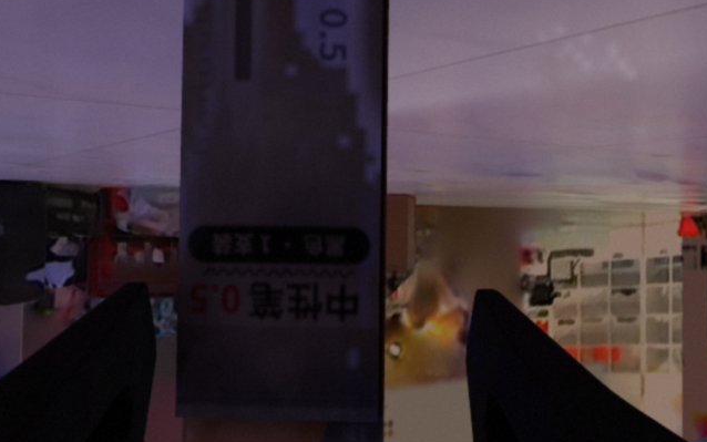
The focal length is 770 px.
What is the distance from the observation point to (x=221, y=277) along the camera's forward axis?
0.12 meters

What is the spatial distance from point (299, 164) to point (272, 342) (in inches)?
1.10

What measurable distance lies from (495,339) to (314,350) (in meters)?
0.03

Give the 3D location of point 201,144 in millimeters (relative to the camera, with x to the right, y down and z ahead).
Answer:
(-24, -12, 119)

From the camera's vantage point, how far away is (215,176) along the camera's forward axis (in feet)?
0.39

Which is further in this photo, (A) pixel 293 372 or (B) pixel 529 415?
(A) pixel 293 372

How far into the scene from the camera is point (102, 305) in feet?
0.33

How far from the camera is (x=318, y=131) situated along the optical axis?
11.9 cm

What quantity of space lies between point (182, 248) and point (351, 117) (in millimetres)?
33

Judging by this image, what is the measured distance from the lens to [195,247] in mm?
119

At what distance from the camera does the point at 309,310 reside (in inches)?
4.71

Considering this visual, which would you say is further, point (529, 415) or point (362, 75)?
point (362, 75)

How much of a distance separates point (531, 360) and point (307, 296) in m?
0.04

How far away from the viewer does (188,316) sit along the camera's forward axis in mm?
119

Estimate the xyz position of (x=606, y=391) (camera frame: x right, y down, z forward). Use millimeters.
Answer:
(26, 17, 81)

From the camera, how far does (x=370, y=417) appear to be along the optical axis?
12.0cm

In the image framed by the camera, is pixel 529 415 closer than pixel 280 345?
Yes

